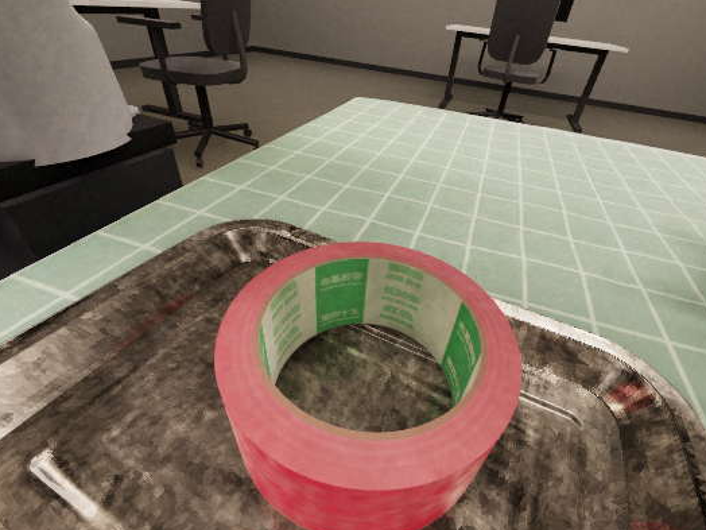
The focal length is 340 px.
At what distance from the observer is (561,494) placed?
4.60 inches

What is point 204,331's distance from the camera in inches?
6.68

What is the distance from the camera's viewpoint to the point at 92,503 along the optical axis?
11.5cm

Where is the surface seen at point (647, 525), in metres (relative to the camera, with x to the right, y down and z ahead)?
(0.099, 0.088, 0.107)

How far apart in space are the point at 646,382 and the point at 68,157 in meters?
0.397

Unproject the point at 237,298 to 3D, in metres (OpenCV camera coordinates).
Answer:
(-0.041, 0.012, 0.125)

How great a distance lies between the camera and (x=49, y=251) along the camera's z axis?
0.286 metres

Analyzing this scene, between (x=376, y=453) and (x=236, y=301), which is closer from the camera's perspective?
(x=376, y=453)

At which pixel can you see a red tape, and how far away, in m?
(474, 359), 0.118 m

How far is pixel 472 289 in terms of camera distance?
134 mm

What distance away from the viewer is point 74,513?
0.373ft

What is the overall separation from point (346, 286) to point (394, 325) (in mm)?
34

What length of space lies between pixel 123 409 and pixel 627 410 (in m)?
0.207

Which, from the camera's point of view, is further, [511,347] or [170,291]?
[170,291]

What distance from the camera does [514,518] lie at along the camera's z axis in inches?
4.40

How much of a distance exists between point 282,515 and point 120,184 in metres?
0.316

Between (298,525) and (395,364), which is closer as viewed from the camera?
(298,525)

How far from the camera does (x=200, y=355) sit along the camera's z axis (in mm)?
159
